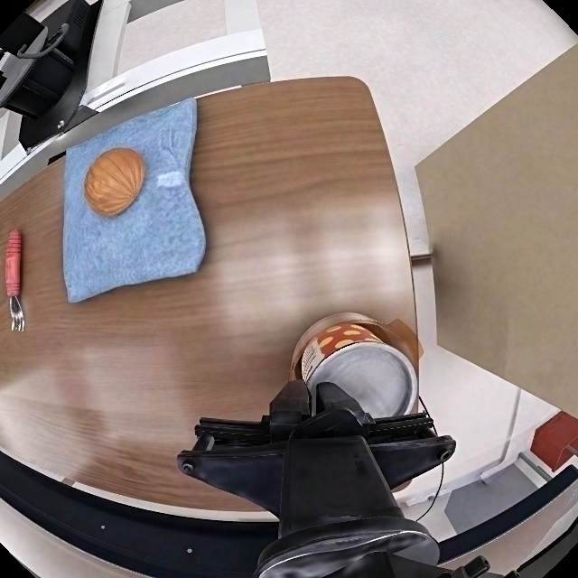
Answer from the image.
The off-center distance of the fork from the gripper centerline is 317 millimetres left.
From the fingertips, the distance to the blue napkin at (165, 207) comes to 157 millimetres.
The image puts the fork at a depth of 177 millimetres.
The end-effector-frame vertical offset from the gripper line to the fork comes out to 77 millimetres up.
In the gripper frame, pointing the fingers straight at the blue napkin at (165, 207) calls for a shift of 99 millimetres left and 117 millimetres up.
